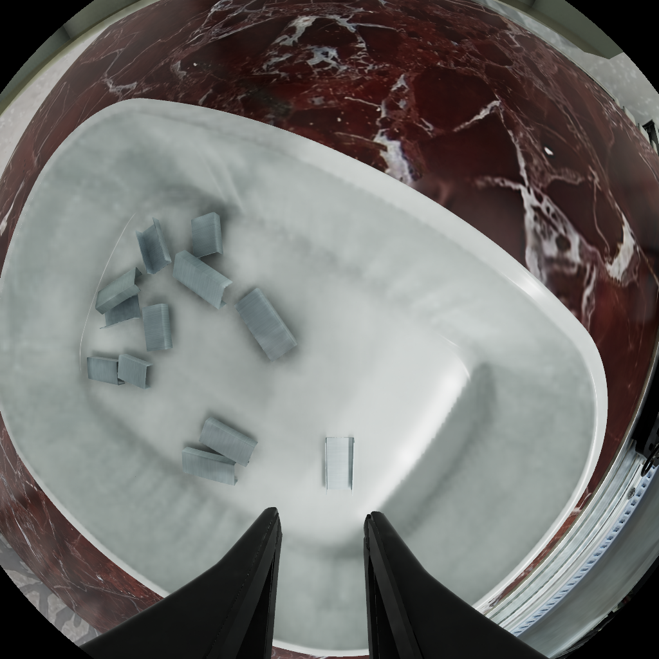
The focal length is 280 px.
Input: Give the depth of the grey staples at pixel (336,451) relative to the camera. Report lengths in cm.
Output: 12.1
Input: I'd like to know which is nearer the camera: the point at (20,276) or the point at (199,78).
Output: point at (20,276)
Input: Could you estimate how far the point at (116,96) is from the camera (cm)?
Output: 12.1
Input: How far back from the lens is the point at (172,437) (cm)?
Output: 12.4
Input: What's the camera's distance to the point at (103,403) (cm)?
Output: 12.4
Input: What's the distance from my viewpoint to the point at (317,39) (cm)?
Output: 11.6
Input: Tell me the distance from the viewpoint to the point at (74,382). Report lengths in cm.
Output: 11.6
